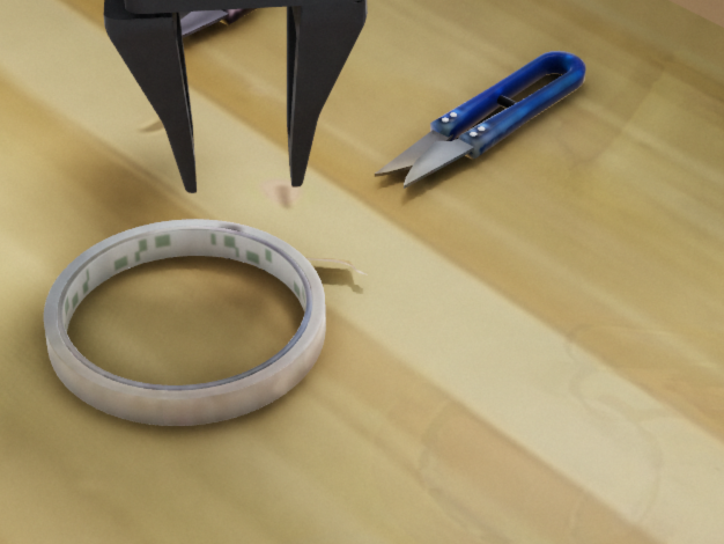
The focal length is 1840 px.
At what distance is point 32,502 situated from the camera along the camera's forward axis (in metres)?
0.55

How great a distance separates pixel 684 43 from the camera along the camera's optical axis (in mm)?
743

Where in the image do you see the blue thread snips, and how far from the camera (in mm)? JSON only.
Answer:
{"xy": [427, 155], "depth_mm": 671}

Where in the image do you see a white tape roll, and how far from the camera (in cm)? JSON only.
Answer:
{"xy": [127, 249], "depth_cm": 62.5}

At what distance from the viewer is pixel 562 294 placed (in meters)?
0.62

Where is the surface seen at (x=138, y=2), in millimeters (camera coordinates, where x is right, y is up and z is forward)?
(-66, 79, 539)

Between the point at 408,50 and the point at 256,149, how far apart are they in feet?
0.30

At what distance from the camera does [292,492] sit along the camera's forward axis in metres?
0.55

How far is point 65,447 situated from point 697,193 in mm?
248

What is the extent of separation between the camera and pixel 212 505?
0.54 metres

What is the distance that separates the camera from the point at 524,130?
695 mm

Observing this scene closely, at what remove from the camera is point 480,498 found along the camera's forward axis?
546mm

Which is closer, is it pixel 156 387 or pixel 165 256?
pixel 156 387

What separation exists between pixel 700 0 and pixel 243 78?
1118mm

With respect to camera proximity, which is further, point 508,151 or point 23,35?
point 23,35

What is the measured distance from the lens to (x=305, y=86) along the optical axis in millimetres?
568

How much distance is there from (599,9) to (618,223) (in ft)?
0.48

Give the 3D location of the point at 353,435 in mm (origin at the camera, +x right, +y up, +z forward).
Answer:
(-3, -50, 567)
